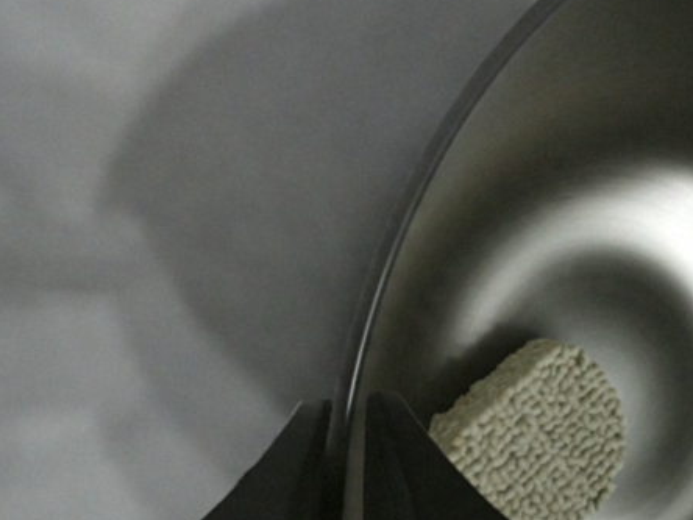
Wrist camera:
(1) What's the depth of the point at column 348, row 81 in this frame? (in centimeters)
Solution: 17.0 centimeters.
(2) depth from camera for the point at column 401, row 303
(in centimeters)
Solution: 14.6 centimeters.
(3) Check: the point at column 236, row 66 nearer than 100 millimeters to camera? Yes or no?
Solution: No.
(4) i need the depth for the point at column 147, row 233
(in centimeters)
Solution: 15.8 centimeters.
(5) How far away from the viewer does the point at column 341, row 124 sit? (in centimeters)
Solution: 16.9 centimeters.
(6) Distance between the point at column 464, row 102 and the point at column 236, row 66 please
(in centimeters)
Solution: 11.3 centimeters.
